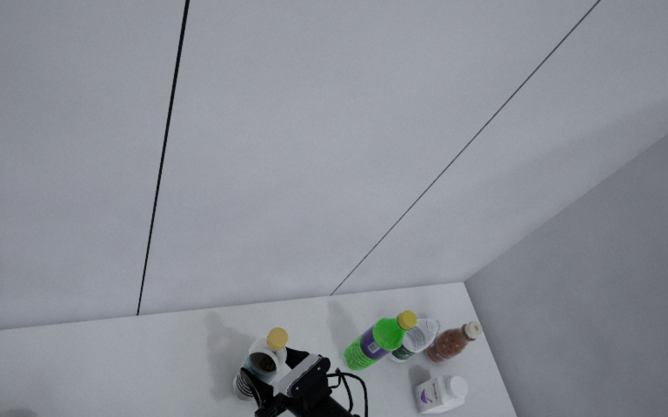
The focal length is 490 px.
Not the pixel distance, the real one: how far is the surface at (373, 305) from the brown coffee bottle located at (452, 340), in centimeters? 19.5
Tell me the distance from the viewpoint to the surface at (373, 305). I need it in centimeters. 113.3
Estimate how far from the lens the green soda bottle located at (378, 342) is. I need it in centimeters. 90.0
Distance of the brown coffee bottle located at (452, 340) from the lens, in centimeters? 103.5
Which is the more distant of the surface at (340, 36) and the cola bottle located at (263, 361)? cola bottle located at (263, 361)
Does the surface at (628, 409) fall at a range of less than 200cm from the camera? Yes.
